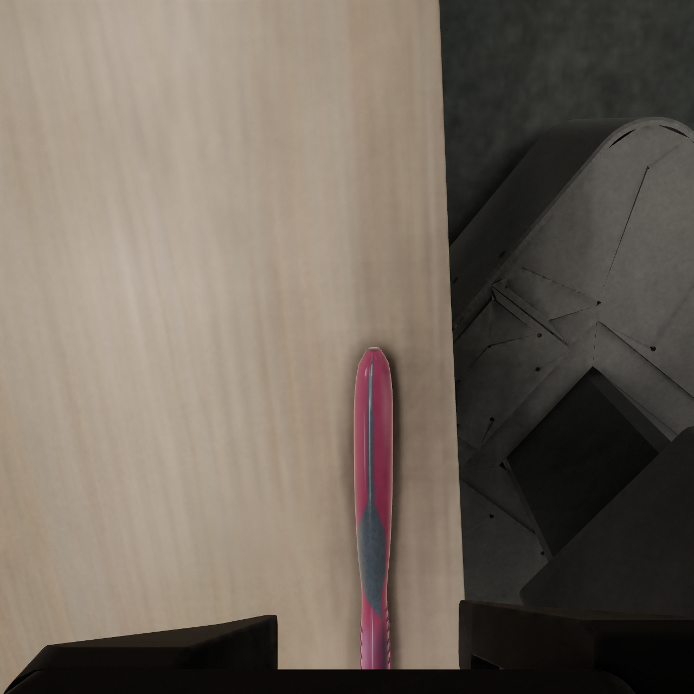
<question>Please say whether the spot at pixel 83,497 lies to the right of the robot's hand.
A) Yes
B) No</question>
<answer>B) No</answer>
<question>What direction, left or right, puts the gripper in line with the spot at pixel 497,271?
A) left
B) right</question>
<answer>B) right</answer>
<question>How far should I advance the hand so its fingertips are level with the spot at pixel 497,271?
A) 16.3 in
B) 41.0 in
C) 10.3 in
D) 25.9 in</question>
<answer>A) 16.3 in</answer>
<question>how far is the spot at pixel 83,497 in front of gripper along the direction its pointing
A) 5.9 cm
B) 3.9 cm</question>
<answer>B) 3.9 cm</answer>
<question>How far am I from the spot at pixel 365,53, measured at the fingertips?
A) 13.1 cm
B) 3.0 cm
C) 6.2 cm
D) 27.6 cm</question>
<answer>A) 13.1 cm</answer>
